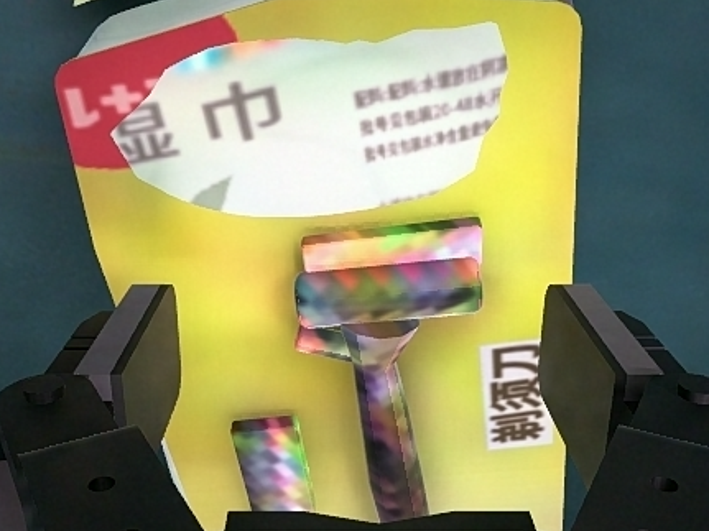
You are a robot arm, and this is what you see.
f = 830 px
Question: I want to know how far the surface at <78, 530> is from the surface at <145, 408>. Use centimetres.
Answer: 5.4 centimeters

Question: Does the camera see the surface at <310, 398> from a shorter distance than the surface at <78, 530>? (yes/no)
Answer: no

Question: Distance of the surface at <55, 140> from the lens, in centimetres?
Answer: 19.9 centimeters

Question: What is the true 3D distance from the surface at <520, 515> to the surface at <619, 153>, in centimetres?
Answer: 13.7 centimeters

Question: How far apart are the surface at <28, 252> and the surface at <55, 140> in real space, point to point, in centimetres?
Answer: 3.4 centimeters

